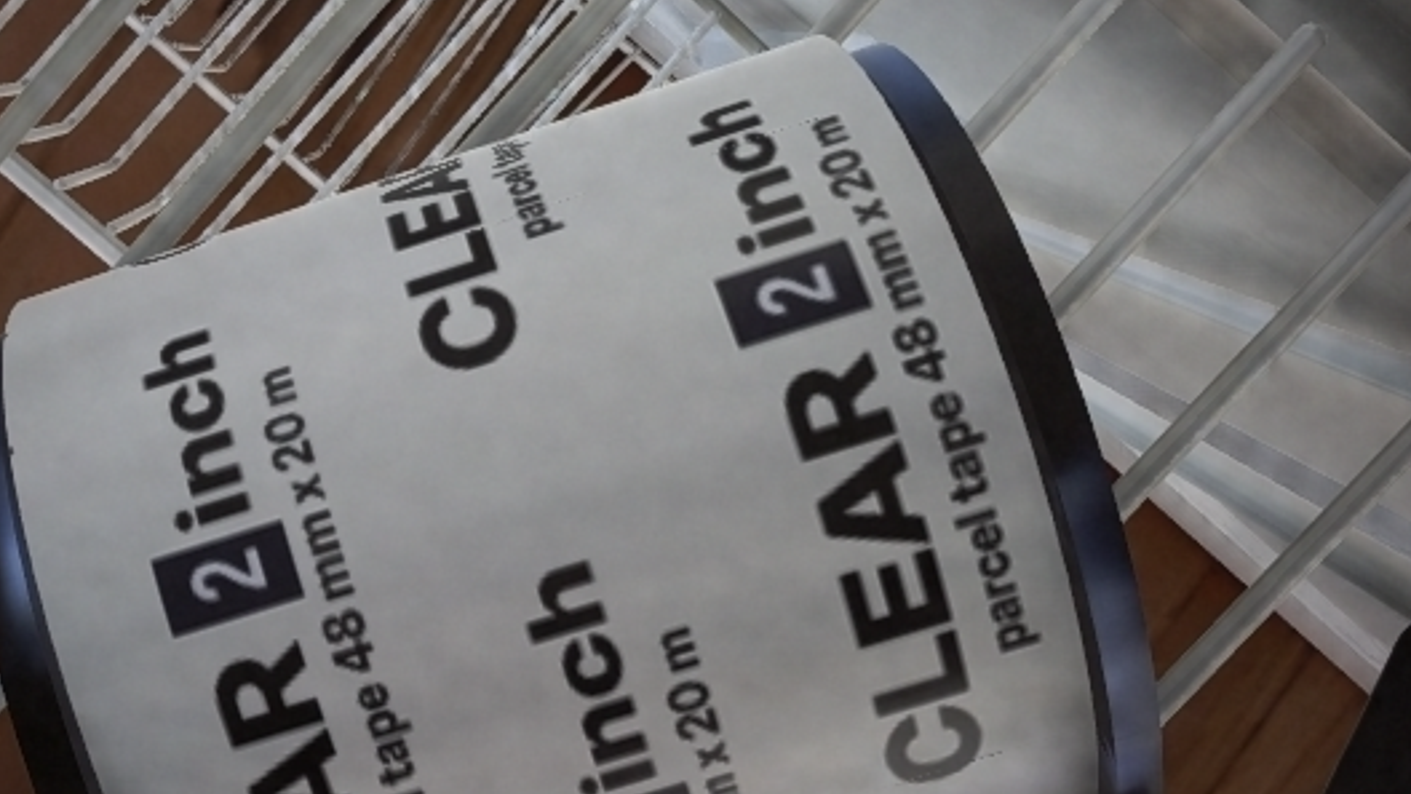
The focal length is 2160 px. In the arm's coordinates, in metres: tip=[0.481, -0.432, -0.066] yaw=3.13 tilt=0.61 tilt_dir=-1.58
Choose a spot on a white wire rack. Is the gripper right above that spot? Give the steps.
White wire rack: at (1270, 217)
Spot straight below the gripper: (479, 561)
Gap right in the picture ≈ 0.090 m
Gap up in the picture ≈ 0.006 m
Picture right, in the arm's axes = (cos(yaw), sin(yaw)) = (cos(3.13), sin(3.13)) = (-1.000, 0.012)
Picture up, in the arm's axes = (-sin(yaw), cos(yaw)) = (-0.012, -1.000)
Move = gap right * picture right + gap up * picture up = 0.090 * (-1.000, 0.012) + 0.006 * (-0.012, -1.000) = (-0.090, -0.005) m
Target = tip + move = (0.481, -0.432) + (-0.090, -0.005) = (0.391, -0.437) m
Distance to move = sqrt((-0.090)^2 + (-0.005)^2) = 0.090 m
Lined up (within 0.02 m)? 0.090 >= 0.02, so no
